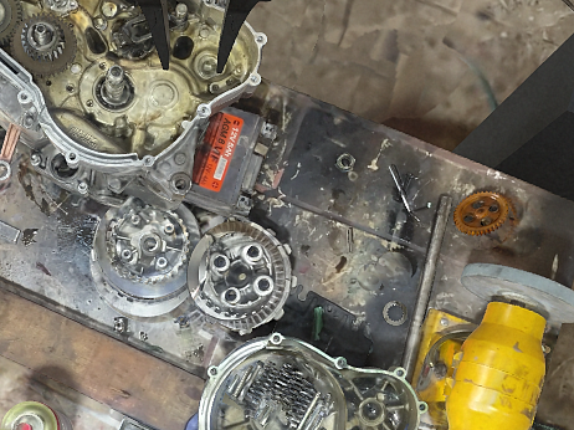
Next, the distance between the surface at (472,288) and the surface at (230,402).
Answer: 282 mm
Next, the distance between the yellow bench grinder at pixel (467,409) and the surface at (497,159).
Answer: 564 mm
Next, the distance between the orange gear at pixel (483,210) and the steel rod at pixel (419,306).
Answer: 129 mm
